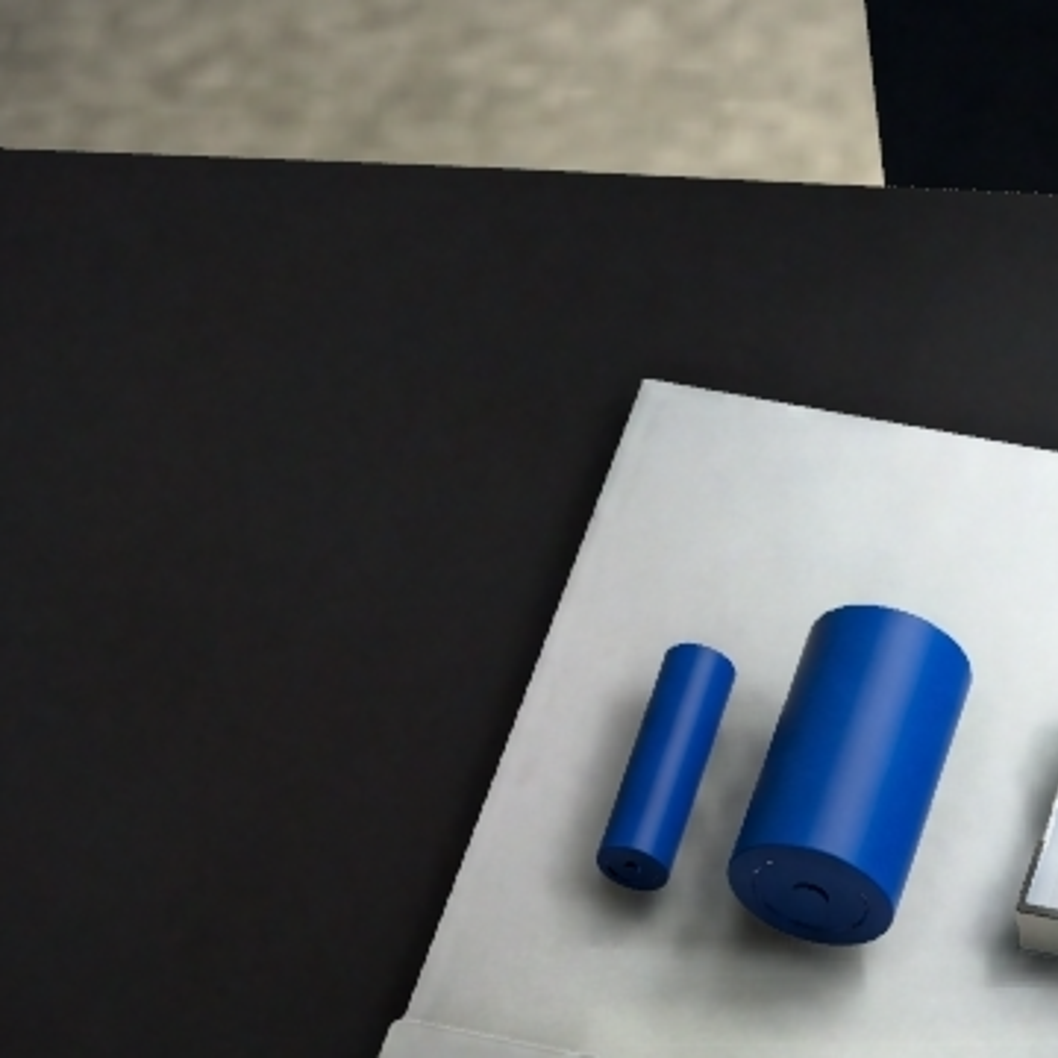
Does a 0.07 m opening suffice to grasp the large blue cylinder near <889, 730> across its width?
yes
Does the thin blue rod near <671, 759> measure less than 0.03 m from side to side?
yes
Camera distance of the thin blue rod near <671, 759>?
1.2 m
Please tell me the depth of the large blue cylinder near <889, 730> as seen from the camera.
1.2 m
